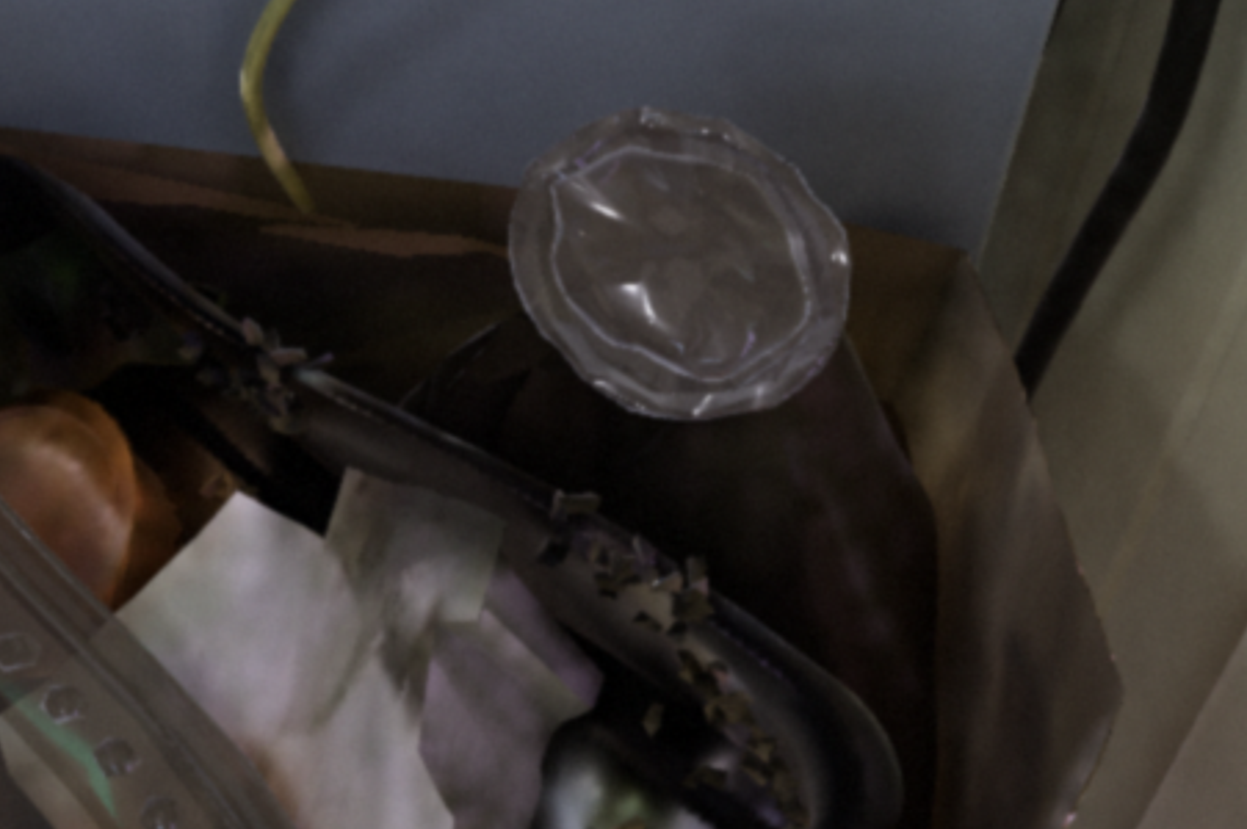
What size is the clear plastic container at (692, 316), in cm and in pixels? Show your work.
Actual size ≈ 5.2 cm
Edges: (577, 130), (784, 400)
Size in the image = √((784 - 577)² + (400 - 130)²) = 340 px
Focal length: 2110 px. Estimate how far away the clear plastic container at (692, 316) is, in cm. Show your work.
Distance from the camera = focal length · actual size / size in the image = 2110 · 5.2 / 340 = 32.3 cm
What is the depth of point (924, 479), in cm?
43.9
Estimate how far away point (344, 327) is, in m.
0.42
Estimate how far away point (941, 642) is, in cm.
39.8
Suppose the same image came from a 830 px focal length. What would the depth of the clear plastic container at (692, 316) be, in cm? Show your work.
Distance from the camera = focal length · actual size / size in the image = 830 · 5.2 / 340 = 12.7 cm
